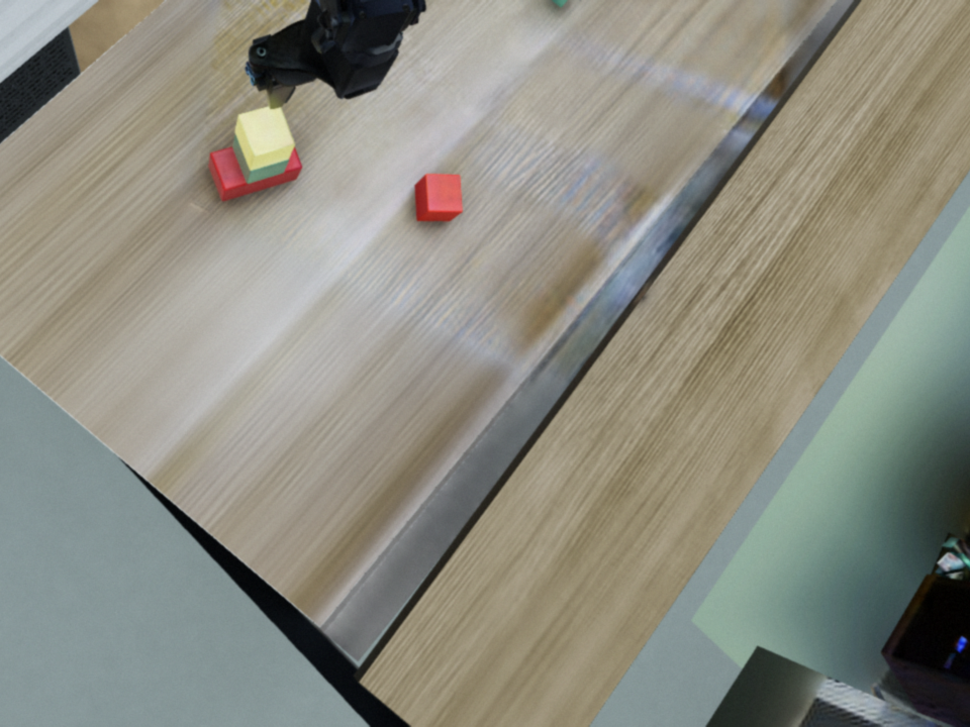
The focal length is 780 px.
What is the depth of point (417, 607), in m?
0.47
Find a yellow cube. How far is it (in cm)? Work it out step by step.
Pixel: (277, 143)
Edges: (256, 110), (272, 163)
Apparent span = √((272 - 256)² + (163 - 110)²) = 55 px
Real span ≈ 3.9 cm
Distance from the camera = focal length · real span / apparent span = 780 · 3.9 / 55 = 55.3 cm
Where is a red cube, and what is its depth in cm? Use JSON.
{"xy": [448, 202], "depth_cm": 60.4}
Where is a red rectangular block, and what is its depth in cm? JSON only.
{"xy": [225, 177], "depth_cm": 55.7}
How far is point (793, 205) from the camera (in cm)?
56.9
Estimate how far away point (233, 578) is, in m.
0.64
